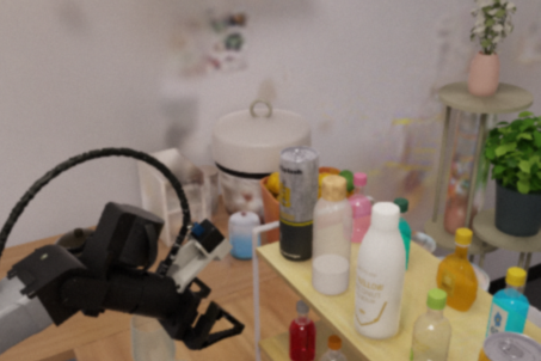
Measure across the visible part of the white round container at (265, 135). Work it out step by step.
True size ≈ 24.9 cm
Edges: (211, 135), (311, 135)
Apparent size = 311 - 211 = 100 px
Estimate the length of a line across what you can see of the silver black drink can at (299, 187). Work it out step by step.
True size ≈ 16.0 cm
Edges: (299, 146), (299, 261)
Apparent size = 261 - 146 = 115 px
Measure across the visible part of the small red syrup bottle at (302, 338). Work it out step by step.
True size ≈ 4.0 cm
Edges: (289, 338), (316, 338)
Apparent size = 316 - 289 = 27 px
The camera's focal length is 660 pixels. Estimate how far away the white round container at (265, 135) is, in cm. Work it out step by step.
Depth = focal length · true size / apparent size = 660 · 24.9 / 100 = 164.3 cm
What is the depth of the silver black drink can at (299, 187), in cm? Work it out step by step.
Depth = focal length · true size / apparent size = 660 · 16.0 / 115 = 91.8 cm
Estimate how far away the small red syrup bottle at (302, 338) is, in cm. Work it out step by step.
Depth = focal length · true size / apparent size = 660 · 4.0 / 27 = 97.8 cm
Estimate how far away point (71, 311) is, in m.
0.732
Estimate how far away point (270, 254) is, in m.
0.939
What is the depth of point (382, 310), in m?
0.741
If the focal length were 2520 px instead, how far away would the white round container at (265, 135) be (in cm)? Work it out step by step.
Depth = focal length · true size / apparent size = 2520 · 24.9 / 100 = 627.5 cm
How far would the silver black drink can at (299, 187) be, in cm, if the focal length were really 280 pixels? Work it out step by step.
Depth = focal length · true size / apparent size = 280 · 16.0 / 115 = 39.0 cm
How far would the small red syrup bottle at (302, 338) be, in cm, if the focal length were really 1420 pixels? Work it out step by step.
Depth = focal length · true size / apparent size = 1420 · 4.0 / 27 = 210.4 cm
